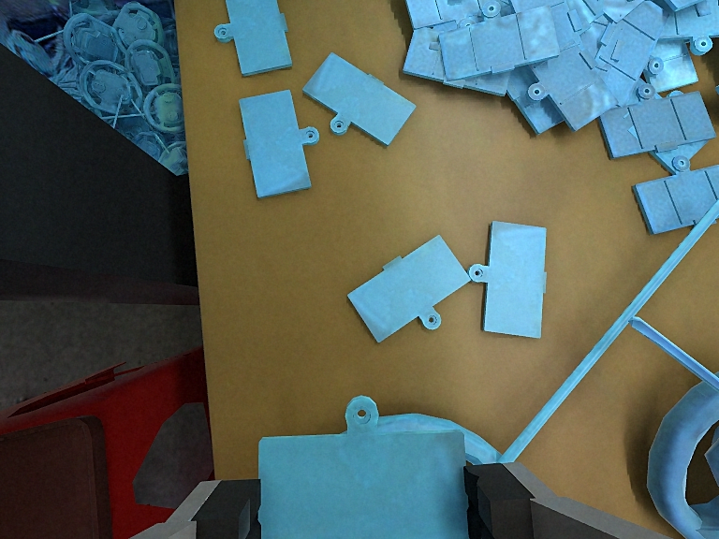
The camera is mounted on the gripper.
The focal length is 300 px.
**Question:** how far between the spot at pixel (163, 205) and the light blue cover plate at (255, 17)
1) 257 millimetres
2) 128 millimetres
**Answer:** 1) 257 millimetres

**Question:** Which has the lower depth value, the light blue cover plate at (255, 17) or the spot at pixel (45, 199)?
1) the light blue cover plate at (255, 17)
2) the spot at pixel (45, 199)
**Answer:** 1) the light blue cover plate at (255, 17)

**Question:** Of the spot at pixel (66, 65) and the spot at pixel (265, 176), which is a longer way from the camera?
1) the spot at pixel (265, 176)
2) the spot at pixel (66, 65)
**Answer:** 2) the spot at pixel (66, 65)

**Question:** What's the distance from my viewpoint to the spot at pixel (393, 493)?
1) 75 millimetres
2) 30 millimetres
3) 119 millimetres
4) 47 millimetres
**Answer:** 1) 75 millimetres

